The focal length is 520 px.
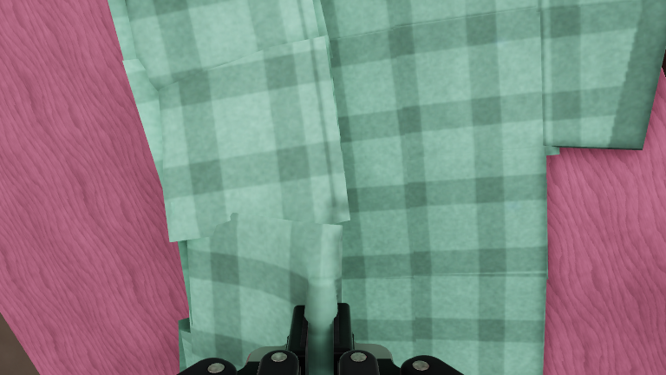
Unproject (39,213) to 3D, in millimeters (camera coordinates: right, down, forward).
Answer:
(-189, 17, 333)

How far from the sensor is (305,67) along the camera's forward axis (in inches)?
8.82

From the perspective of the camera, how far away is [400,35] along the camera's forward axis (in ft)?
0.862

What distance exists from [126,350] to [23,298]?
0.260 ft

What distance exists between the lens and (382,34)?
264 mm

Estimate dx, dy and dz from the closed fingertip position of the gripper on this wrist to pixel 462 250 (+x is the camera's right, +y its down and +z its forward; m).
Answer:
(0.076, -0.021, 0.080)

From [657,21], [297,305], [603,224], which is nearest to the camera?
[297,305]

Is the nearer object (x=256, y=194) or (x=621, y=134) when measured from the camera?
(x=256, y=194)

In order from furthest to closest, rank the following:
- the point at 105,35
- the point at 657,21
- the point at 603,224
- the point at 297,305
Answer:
the point at 105,35, the point at 603,224, the point at 657,21, the point at 297,305

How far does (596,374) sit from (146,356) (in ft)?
0.917

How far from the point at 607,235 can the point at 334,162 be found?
159 mm

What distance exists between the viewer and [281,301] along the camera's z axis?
21.7 centimetres

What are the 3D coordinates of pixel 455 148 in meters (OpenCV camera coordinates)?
(0.065, -0.020, 0.272)

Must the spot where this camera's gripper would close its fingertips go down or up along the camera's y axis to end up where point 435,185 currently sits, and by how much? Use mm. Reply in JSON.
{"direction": "up", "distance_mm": 57}

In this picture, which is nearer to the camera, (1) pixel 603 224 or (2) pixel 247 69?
(2) pixel 247 69

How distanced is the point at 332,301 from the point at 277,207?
5.0cm

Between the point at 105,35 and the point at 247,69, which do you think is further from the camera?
the point at 105,35

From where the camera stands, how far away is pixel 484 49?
257 mm

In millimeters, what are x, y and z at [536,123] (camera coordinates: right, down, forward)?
(103, -32, 262)

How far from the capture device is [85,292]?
0.342 meters

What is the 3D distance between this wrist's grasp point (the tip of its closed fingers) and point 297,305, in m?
0.013

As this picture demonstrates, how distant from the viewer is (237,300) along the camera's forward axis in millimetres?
232

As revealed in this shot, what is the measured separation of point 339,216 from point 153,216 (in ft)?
0.508

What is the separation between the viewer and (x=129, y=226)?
0.324 meters

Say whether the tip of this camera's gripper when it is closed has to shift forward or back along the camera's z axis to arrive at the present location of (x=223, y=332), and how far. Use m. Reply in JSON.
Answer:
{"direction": "forward", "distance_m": 0.034}

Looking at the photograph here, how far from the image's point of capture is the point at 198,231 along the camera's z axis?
9.07 inches

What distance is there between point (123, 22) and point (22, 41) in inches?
4.73
